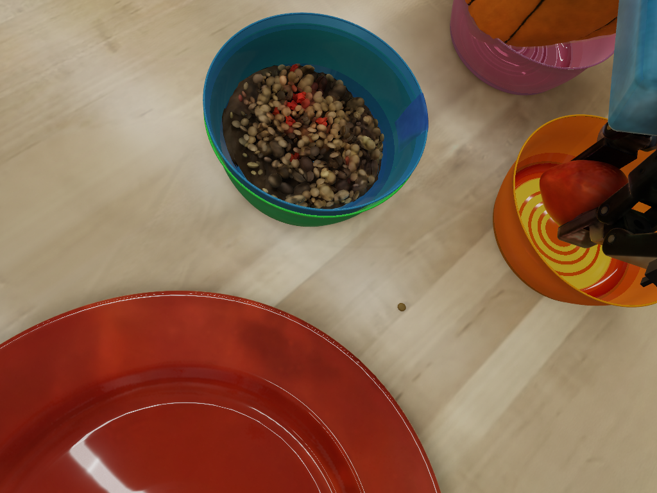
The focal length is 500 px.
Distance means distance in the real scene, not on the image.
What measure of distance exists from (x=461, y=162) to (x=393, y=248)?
0.268 feet

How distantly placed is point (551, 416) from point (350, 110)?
0.215m

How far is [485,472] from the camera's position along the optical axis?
27.6 centimetres

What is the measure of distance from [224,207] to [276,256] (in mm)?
42

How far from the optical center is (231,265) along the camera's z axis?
0.284m

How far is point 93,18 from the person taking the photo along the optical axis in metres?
0.316

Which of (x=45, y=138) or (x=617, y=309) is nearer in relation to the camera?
(x=45, y=138)

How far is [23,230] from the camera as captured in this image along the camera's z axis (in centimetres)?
26.8

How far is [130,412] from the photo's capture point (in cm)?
24.7

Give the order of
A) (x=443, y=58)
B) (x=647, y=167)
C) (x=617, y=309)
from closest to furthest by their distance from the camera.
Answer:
(x=647, y=167) → (x=617, y=309) → (x=443, y=58)

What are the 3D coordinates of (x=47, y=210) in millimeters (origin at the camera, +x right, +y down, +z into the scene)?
(-153, -20, 274)

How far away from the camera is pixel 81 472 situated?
0.234m

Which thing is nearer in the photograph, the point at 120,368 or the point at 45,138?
the point at 120,368

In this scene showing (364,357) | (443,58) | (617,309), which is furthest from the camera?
(443,58)

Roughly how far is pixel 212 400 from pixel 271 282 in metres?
0.070

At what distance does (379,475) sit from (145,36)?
0.292m

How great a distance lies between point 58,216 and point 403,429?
8.42 inches

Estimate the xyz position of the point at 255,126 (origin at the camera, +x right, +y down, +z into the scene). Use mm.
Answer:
(-41, -67, 281)

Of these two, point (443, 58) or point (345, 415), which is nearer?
point (345, 415)

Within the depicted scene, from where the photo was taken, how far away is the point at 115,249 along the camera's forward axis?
27.4cm

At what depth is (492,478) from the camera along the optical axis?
0.904 feet

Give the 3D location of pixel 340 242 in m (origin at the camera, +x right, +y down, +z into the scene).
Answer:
(0.007, -0.002, 0.302)

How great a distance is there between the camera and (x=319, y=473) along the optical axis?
0.834 feet
